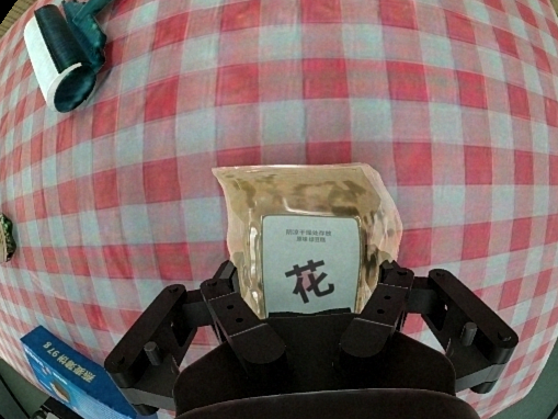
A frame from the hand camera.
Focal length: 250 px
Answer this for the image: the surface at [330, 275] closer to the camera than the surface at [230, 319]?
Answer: No
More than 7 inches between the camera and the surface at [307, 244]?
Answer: No
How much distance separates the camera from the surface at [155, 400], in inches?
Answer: 2.2 inches
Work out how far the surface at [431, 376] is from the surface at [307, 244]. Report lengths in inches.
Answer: 3.0 inches
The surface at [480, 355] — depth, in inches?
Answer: 2.0 inches
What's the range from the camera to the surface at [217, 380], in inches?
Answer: 2.2 inches
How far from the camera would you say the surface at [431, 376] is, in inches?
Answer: 1.8 inches
